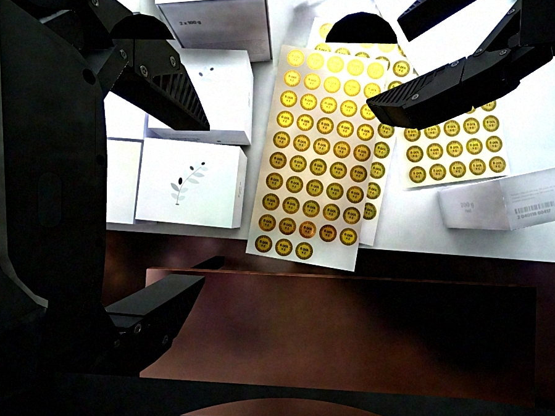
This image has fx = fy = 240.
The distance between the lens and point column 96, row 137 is 7 cm.
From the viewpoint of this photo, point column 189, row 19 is 24 cm away.
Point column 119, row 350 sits 10 cm from the camera.
